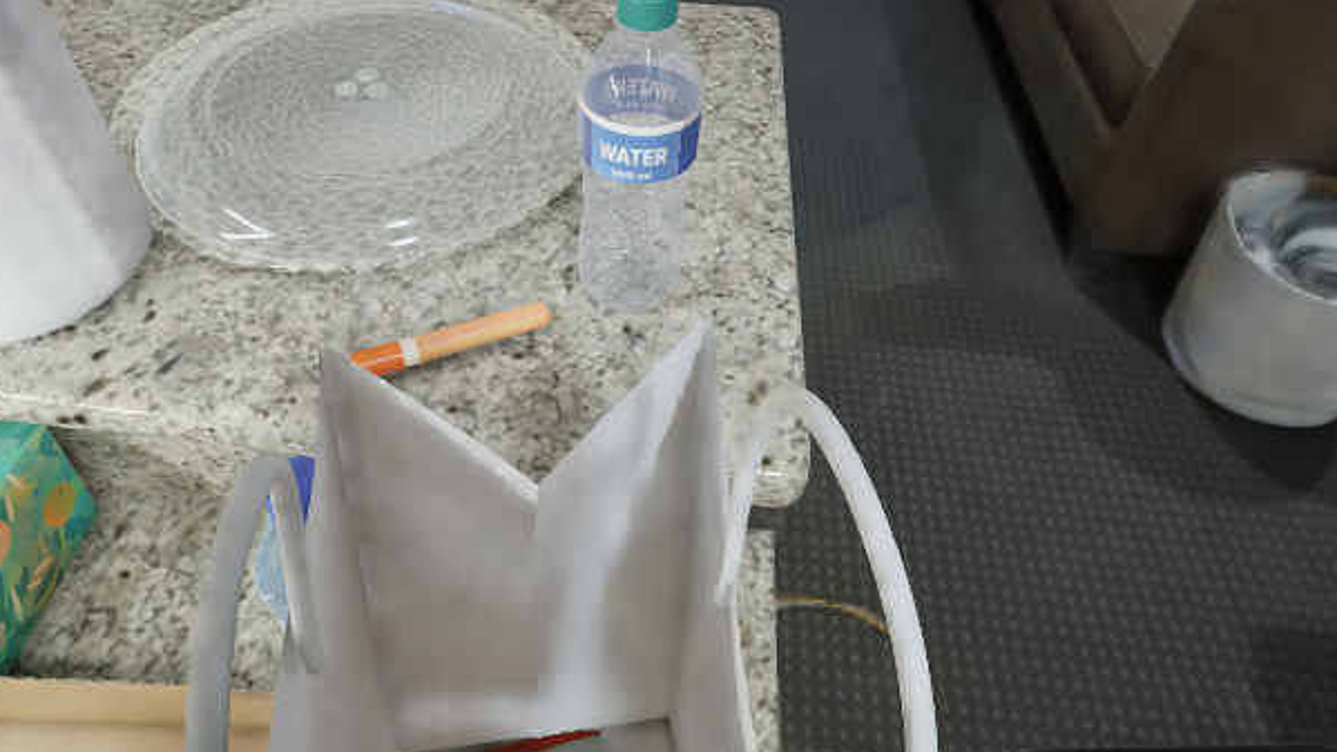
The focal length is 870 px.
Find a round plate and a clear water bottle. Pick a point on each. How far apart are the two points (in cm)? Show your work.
Round plate: at (289, 126), depth ~ 61.4 cm
Clear water bottle: at (646, 143), depth ~ 43.8 cm
Difference across the image ~ 24.3 cm
Depth difference = 61.4 - 43.8 = 17.6 cm
Total distance = sqrt(difference across the image**2 + depth difference**2) = sqrt(24.3**2 + 17.6**2) = 30.0 cm
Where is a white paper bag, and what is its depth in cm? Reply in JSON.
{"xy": [451, 608], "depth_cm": 31.4}
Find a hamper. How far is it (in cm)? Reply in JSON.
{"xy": [1242, 309], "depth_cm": 155.0}
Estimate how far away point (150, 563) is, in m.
0.55
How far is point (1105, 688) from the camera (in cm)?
132.5
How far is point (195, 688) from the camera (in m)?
0.10
